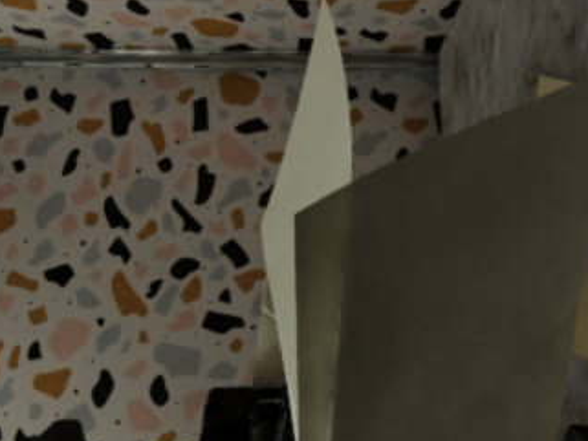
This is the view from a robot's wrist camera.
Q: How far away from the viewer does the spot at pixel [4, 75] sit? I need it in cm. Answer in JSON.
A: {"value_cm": 93}
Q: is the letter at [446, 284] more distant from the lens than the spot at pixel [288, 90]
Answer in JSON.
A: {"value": false}
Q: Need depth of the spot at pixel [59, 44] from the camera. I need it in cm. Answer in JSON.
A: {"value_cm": 89}
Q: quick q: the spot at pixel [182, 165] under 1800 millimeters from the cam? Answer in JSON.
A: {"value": true}
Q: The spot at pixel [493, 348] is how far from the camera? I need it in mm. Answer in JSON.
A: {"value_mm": 157}
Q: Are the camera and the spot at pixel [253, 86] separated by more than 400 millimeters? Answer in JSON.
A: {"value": true}
